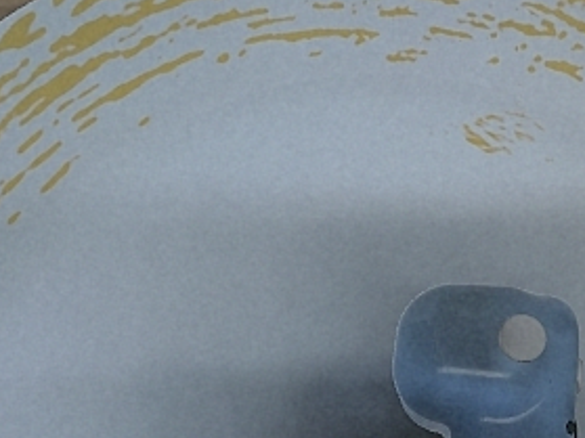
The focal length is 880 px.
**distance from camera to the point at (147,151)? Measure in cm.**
19.1 centimeters

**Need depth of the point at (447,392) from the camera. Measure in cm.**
13.7 centimeters

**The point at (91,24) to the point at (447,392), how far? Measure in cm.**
10.4 centimeters

